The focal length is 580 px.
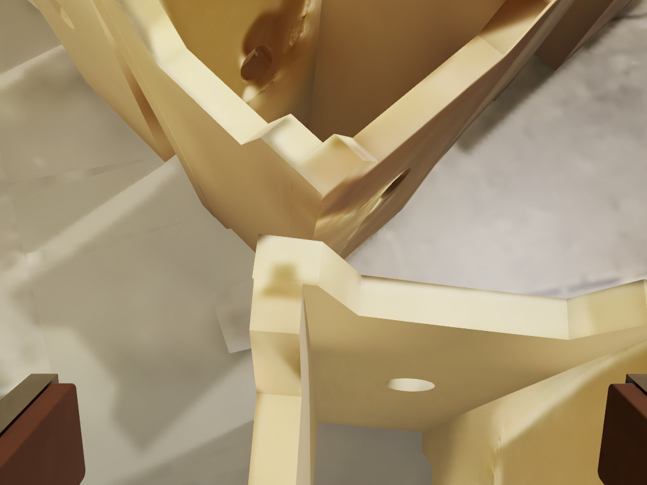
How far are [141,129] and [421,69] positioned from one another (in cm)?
14.6

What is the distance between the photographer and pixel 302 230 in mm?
168

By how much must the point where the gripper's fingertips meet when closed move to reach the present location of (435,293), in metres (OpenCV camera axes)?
(0.023, -0.015, 0.047)

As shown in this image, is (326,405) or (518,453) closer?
(518,453)

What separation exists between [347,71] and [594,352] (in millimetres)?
154

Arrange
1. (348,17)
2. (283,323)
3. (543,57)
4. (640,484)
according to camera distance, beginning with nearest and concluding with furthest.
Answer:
(640,484) < (283,323) < (348,17) < (543,57)

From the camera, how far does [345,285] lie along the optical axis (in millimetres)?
124

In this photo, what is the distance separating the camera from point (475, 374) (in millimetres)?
162

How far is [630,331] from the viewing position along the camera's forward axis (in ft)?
0.395

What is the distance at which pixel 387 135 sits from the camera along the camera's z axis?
0.151 meters

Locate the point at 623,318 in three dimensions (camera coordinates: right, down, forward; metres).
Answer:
(0.062, 0.016, 0.120)

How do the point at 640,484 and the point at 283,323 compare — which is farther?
the point at 283,323

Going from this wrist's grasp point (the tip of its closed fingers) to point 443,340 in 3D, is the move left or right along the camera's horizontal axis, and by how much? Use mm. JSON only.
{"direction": "right", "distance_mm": 26}

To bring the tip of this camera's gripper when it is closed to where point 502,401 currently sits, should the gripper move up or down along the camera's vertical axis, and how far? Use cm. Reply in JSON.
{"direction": "down", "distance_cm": 2.4}

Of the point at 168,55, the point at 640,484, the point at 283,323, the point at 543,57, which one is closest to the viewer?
the point at 640,484

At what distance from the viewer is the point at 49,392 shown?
0.254ft

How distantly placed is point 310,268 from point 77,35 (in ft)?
0.582

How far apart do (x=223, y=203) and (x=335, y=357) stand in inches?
4.19

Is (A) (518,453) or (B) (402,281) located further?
(A) (518,453)

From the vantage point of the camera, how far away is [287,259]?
116 millimetres

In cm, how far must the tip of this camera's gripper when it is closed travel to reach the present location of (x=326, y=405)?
14.4

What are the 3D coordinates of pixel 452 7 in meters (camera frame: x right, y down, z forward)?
(0.040, -0.074, 0.181)

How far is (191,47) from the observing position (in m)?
0.190

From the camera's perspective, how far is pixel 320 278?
11.6cm

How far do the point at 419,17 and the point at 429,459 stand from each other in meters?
0.175

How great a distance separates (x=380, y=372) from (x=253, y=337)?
0.224ft

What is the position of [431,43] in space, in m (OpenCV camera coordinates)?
(0.037, -0.068, 0.197)
